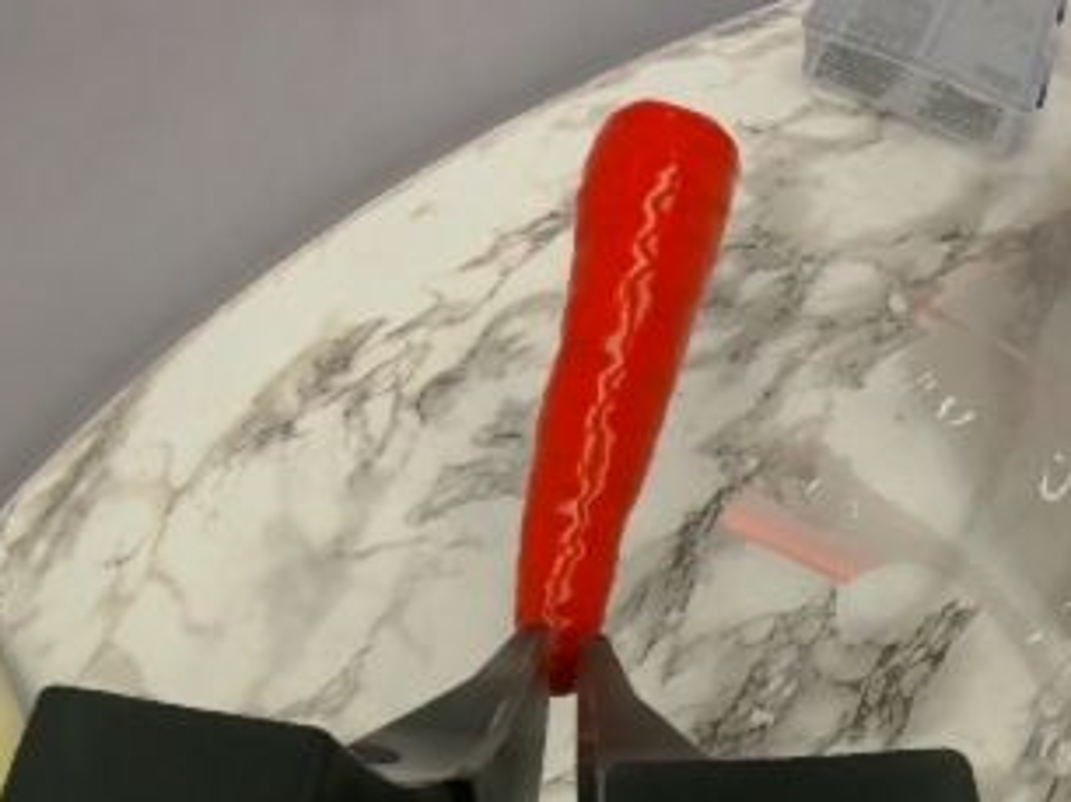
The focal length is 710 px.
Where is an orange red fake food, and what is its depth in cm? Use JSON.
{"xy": [663, 183], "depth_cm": 15.7}
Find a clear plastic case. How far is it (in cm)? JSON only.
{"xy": [925, 8], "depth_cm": 30.6}
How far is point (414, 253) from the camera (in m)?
0.314
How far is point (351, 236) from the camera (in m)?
0.322
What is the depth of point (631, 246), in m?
0.155
